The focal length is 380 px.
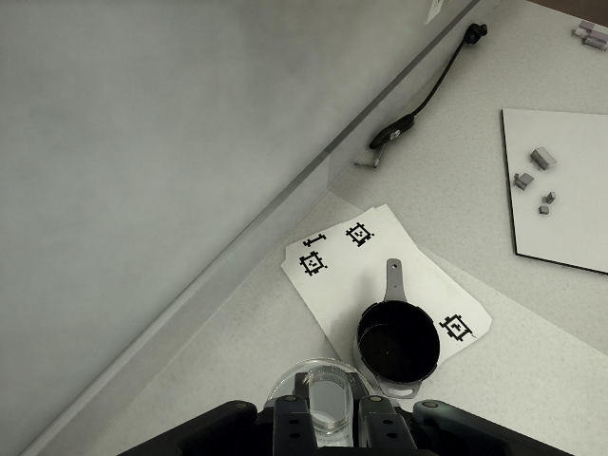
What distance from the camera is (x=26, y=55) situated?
0.754ft

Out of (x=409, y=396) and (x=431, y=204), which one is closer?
(x=409, y=396)

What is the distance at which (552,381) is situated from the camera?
57.1 cm

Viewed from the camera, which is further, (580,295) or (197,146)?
(580,295)

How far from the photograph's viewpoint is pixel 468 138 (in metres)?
0.837

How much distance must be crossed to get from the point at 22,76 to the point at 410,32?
673mm

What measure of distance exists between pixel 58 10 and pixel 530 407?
2.268 ft

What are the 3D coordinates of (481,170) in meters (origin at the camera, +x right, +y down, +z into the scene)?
(0.363, -0.118, 0.788)

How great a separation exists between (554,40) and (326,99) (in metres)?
0.841

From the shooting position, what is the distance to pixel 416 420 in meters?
0.136

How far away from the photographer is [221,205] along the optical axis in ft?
1.639

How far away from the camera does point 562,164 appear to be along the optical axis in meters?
0.786

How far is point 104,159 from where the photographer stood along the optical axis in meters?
0.315

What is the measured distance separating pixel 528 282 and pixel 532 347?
0.369 ft

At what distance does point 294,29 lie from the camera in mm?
430

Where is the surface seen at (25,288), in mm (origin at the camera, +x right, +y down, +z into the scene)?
(-231, 50, 318)

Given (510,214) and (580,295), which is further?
(510,214)

